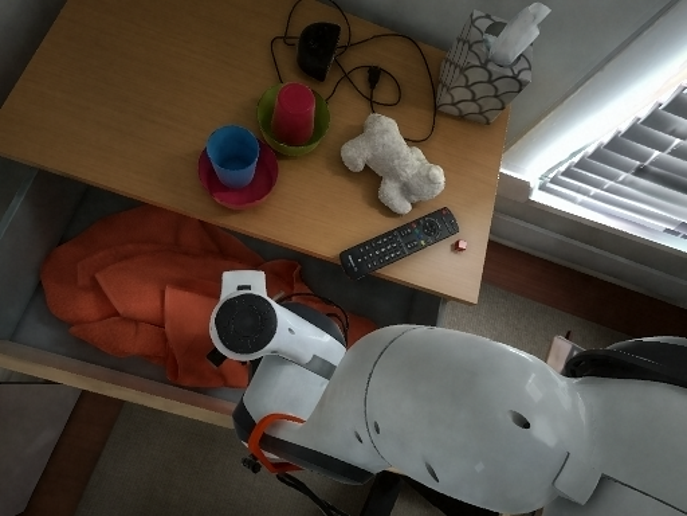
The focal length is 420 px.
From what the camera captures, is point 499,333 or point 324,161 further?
point 499,333

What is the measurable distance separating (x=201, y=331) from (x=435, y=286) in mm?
434

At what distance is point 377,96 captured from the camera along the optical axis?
0.77 m

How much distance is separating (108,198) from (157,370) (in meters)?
0.36

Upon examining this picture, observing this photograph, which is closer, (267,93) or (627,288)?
(267,93)

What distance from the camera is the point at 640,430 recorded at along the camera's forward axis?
222 mm

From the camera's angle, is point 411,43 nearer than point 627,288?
Yes

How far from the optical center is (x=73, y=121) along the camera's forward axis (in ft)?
2.11

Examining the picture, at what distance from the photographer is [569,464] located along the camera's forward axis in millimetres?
223

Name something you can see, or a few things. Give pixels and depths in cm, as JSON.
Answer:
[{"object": "white plush toy", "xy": [376, 137], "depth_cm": 65.0}, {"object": "black remote control", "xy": [400, 237], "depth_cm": 67.6}, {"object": "pink cup", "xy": [295, 128], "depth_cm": 66.1}, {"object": "patterned tissue box", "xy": [503, 59], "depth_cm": 67.1}, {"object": "blue cup", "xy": [236, 147], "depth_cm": 65.3}]

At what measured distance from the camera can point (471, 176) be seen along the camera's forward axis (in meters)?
0.76

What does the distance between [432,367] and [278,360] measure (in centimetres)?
29.0

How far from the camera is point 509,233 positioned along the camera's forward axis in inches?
60.46

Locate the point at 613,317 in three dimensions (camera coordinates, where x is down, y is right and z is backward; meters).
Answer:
(0.232, 1.050, -1.616)

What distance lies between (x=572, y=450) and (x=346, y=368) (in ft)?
0.55

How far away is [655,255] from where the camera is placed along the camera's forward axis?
1429 mm

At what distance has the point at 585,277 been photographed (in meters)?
1.64

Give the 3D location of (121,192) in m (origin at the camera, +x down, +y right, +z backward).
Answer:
(-0.100, -0.342, -0.641)
